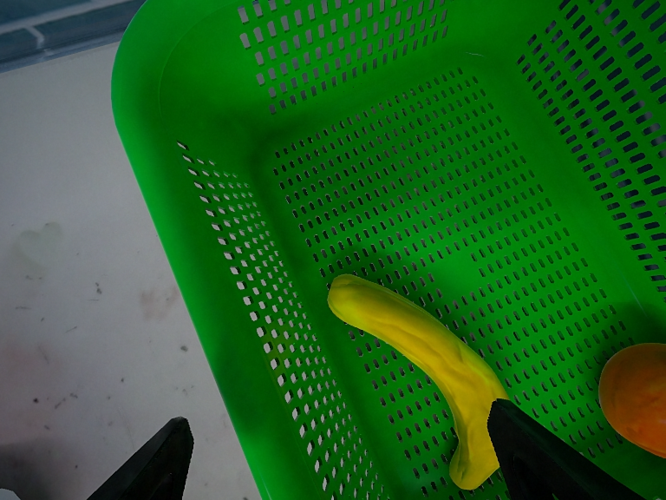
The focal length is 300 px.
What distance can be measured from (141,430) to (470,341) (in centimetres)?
22.9

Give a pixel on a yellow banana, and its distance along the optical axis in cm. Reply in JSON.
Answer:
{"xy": [467, 402], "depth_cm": 15.9}

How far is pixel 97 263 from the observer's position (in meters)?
0.216

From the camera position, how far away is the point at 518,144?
0.215 metres

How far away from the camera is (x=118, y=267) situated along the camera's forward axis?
21.5 cm

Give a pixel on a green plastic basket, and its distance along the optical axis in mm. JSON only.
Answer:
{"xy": [154, 91], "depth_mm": 132}

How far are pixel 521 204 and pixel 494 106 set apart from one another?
76 millimetres

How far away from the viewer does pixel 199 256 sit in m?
0.114

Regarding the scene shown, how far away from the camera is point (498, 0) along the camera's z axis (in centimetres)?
19.0

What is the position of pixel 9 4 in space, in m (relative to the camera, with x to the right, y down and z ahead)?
(-0.245, -0.186, 0.224)

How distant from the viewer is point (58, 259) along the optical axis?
0.711 feet

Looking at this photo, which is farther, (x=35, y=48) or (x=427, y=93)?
(x=35, y=48)

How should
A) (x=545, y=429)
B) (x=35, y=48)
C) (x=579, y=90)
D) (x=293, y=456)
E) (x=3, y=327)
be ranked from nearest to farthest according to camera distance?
1. (x=545, y=429)
2. (x=293, y=456)
3. (x=579, y=90)
4. (x=3, y=327)
5. (x=35, y=48)

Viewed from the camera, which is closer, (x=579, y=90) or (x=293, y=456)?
(x=293, y=456)

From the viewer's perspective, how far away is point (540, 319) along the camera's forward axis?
20.0cm

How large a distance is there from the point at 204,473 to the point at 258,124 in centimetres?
23.7

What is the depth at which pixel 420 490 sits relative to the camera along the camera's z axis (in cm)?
18.6

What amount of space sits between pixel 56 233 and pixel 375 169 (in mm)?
240

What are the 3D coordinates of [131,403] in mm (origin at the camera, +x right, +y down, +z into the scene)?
(-138, 105, 202)
